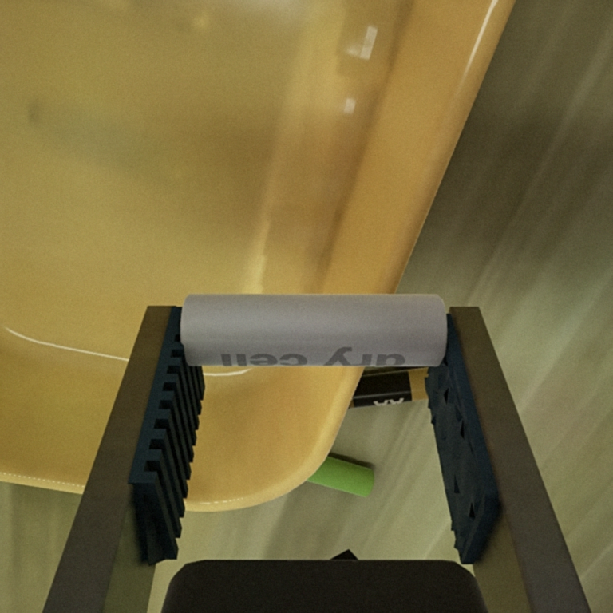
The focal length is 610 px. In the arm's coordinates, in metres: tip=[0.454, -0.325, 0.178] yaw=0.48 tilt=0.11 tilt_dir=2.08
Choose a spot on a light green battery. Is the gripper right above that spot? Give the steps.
Light green battery: pixel (361, 477)
Where the gripper would land: (310, 161)
Gap right in the image ≈ 0.027 m
Gap up in the image ≈ -0.161 m
Image right, in the arm's axes = (cos(yaw), sin(yaw)) = (cos(0.48), sin(0.48)) = (0.887, 0.462)
Image up, in the arm's axes = (-sin(yaw), cos(yaw)) = (-0.462, 0.887)
Move = gap right × image right + gap up × image up = 0.027 × (0.887, 0.462) + (-0.161) × (-0.462, 0.887) = (0.098, -0.130) m
New position = tip + move = (0.454, -0.325) + (0.098, -0.130) = (0.552, -0.455) m
Length of the move = √(0.098² + (-0.130)²) = 0.163 m
Lined up (within 0.02 m)? 0.163 ≥ 0.02, so no
